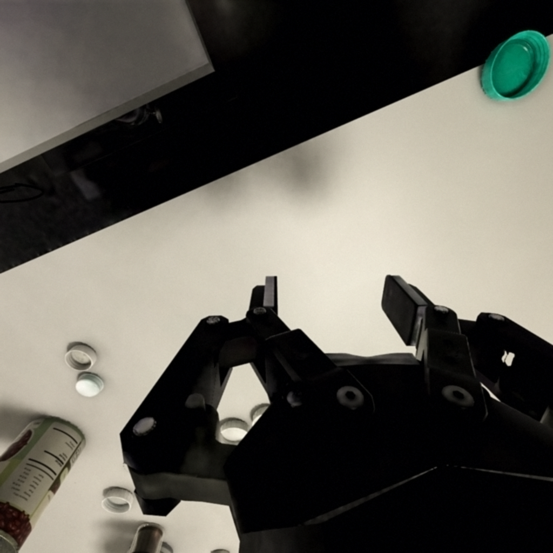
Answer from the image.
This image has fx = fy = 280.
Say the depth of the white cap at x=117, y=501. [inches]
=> The camera is 16.5 in from the white cap at x=117, y=501.
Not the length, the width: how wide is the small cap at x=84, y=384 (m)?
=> Around 0.027 m, I'd say.
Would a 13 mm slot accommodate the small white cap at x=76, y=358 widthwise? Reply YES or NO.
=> NO
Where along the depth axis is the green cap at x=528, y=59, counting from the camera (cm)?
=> Approximately 20.9 cm.
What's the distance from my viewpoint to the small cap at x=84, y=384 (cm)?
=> I'd estimate 31.7 cm.
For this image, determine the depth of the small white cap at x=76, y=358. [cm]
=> Roughly 31.3 cm.
